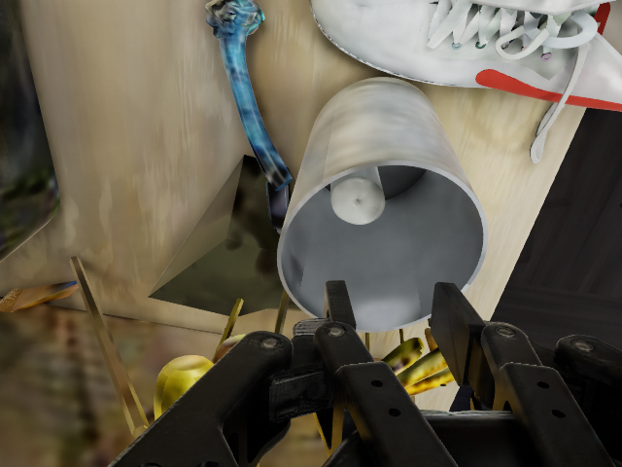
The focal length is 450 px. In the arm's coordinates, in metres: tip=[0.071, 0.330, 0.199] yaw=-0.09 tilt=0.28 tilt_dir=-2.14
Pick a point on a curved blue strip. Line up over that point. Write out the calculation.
Curved blue strip: at (243, 22)
Going straight down, the gripper lands at: (376, 140)
Error right in the picture ≈ -0.091 m
Error up in the picture ≈ 0.073 m
Picture right, in the arm's axes = (cos(yaw), sin(yaw)) = (cos(-0.09), sin(-0.09)) = (0.996, -0.090)
Picture up, in the arm's axes = (-sin(yaw), cos(yaw)) = (0.090, 0.996)
Move = error right × picture right + error up × picture up = -0.091 × (0.996, -0.090) + 0.073 × (0.090, 0.996) = (-0.084, 0.081) m
Goal = tip + move = (0.071, 0.330) + (-0.084, 0.081) = (-0.013, 0.411) m
Length of the move = √((-0.084)² + 0.081²) = 0.117 m
Lined up already (within 0.02 m)? 0.117 ≥ 0.02, so no
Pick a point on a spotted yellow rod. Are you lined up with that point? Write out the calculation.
Spotted yellow rod: at (398, 364)
Going straight down, the gripper lands at: (376, 140)
Error right in the picture ≈ 0.024 m
Error up in the picture ≈ -0.100 m
Picture right, in the arm's axes = (cos(yaw), sin(yaw)) = (cos(-0.09), sin(-0.09)) = (0.996, -0.090)
Picture up, in the arm's axes = (-sin(yaw), cos(yaw)) = (0.090, 0.996)
Move = error right × picture right + error up × picture up = 0.024 × (0.996, -0.090) + (-0.100) × (0.090, 0.996) = (0.015, -0.102) m
Goal = tip + move = (0.071, 0.330) + (0.015, -0.102) = (0.086, 0.228) m
Length of the move = √(0.015² + (-0.102)²) = 0.103 m
Lined up (within 0.02 m)? 0.103 ≥ 0.02, so no
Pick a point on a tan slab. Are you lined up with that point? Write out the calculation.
Tan slab: at (29, 294)
Going straight down, the gripper lands at: (376, 140)
Error right in the picture ≈ -0.314 m
Error up in the picture ≈ -0.181 m
Picture right, in the arm's axes = (cos(yaw), sin(yaw)) = (cos(-0.09), sin(-0.09)) = (0.996, -0.090)
Picture up, in the arm's axes = (-sin(yaw), cos(yaw)) = (0.090, 0.996)
Move = error right × picture right + error up × picture up = -0.314 × (0.996, -0.090) + (-0.181) × (0.090, 0.996) = (-0.329, -0.152) m
Goal = tip + move = (0.071, 0.330) + (-0.329, -0.152) = (-0.258, 0.178) m
Length of the move = √((-0.329)² + (-0.152)²) = 0.362 m
Lined up (within 0.02 m)? 0.362 ≥ 0.02, so no
